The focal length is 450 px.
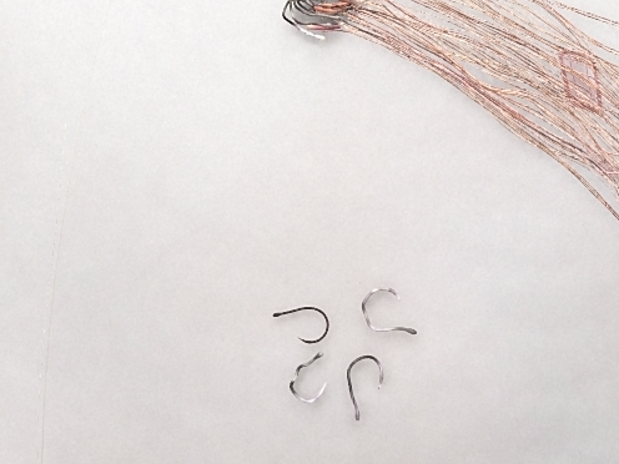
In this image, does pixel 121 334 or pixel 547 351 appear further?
pixel 121 334

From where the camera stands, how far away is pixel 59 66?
26.7 centimetres

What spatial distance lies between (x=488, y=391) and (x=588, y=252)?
92 millimetres

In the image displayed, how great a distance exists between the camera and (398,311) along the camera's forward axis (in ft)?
0.727

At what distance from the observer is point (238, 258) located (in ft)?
0.767

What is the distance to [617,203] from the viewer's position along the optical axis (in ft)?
0.709

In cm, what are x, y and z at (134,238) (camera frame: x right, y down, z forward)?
(-10.0, 0.3, 24.2)

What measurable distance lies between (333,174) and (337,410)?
12.3cm

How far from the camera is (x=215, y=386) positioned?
0.739ft

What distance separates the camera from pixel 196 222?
239mm

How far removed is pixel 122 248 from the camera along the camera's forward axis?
24.2 centimetres

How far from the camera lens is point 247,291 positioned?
231 mm

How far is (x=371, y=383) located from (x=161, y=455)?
0.126 meters

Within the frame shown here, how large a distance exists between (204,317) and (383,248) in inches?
3.99

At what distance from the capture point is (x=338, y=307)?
22.5cm

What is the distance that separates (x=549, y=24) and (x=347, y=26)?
12.5 cm

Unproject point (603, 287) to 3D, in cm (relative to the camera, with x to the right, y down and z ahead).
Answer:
(16.5, 2.6, 21.1)

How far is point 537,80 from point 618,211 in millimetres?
86

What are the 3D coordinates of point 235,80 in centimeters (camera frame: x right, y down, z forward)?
(-4.1, -8.9, 24.9)

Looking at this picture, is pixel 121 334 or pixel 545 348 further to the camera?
pixel 121 334

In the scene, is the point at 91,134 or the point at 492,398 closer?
the point at 492,398
